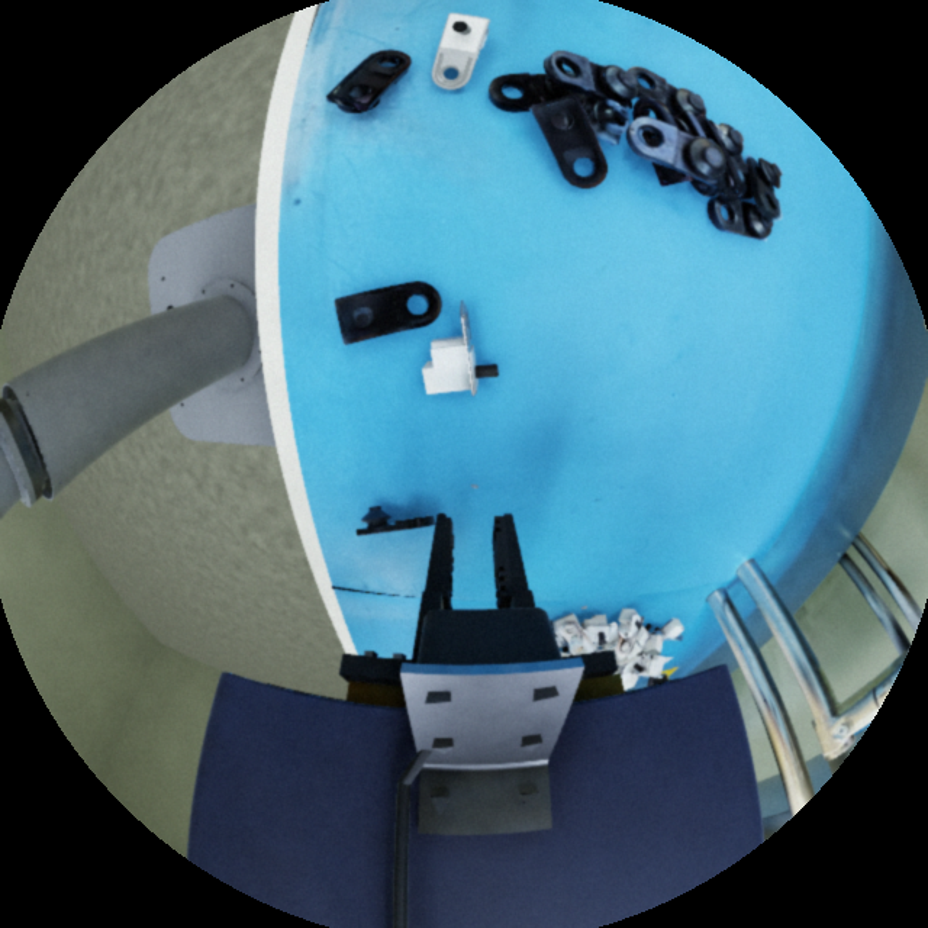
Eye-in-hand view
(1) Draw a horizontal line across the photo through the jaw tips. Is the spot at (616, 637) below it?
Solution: Yes.
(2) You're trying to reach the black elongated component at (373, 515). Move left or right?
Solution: Relative to the gripper, the black elongated component at (373, 515) is on the left.
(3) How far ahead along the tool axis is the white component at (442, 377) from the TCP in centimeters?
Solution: The forward distance from the fingertips along the tool axis to the white component at (442, 377) is 4.2 centimeters.
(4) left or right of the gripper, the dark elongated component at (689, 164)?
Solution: Relative to the gripper, the dark elongated component at (689, 164) is on the right.
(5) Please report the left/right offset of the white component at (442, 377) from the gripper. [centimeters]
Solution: The left/right gap between the gripper fingers and the white component at (442, 377) measures 1.3 centimeters to the left.
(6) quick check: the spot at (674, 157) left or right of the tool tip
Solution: Horizontally, the spot at (674, 157) is offset from the gripper to the right.
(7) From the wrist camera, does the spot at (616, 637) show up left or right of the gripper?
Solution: Aligning the TCP with the spot at (616, 637) requires a shift to the right.
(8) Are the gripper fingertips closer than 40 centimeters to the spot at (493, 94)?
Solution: Yes
